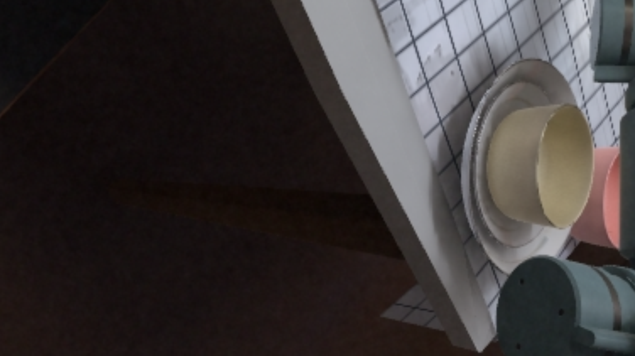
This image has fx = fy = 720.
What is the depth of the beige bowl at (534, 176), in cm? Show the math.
Actual size ≈ 10.2 cm
Opposite edges: (540, 106), (540, 225)
Apparent size = 225 - 106 = 119 px
Depth = focal length * actual size / apparent size = 720 * 10.2 / 119 = 61.7 cm
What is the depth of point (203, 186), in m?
1.00
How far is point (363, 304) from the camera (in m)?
1.62
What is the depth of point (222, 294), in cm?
134.4
